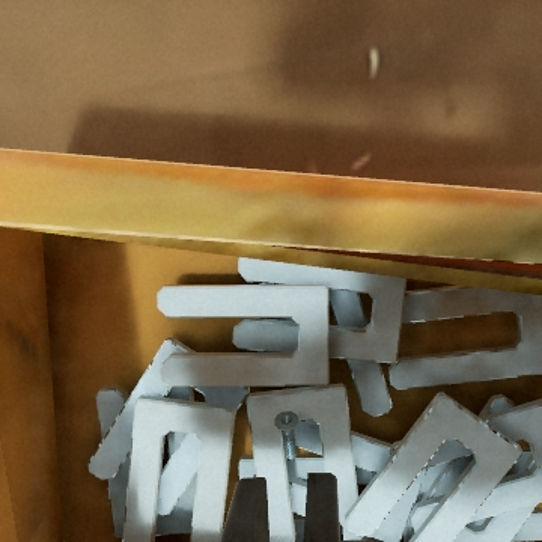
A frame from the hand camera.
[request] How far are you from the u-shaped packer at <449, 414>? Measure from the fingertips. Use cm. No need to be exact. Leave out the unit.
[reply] 6
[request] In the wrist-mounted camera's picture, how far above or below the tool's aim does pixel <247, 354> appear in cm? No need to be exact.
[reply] up by 3
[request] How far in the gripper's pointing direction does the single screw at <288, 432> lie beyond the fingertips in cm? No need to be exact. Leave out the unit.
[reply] 4
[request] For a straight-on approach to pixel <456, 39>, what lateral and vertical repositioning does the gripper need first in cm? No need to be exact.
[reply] right by 5, then up by 12
